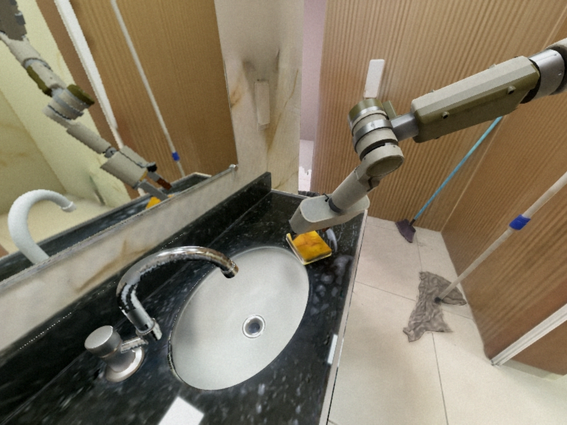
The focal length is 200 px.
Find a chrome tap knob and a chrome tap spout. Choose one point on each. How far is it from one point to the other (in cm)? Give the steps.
Chrome tap knob: pixel (96, 340), depth ≈ 26.7 cm
Chrome tap spout: pixel (130, 303), depth ≈ 25.1 cm
Difference across the image ≈ 8.3 cm
Depth difference = 26.7 - 25.1 = 1.6 cm
Distance = √(difference across the image² + depth difference²) = √(8.3² + 1.6²) = 8.5 cm
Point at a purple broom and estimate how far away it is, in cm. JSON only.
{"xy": [402, 225], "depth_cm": 192.3}
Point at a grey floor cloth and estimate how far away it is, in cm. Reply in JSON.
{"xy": [427, 321], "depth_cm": 118.7}
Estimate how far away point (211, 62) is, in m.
0.439
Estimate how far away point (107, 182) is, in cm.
31.5
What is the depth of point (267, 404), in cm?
28.2
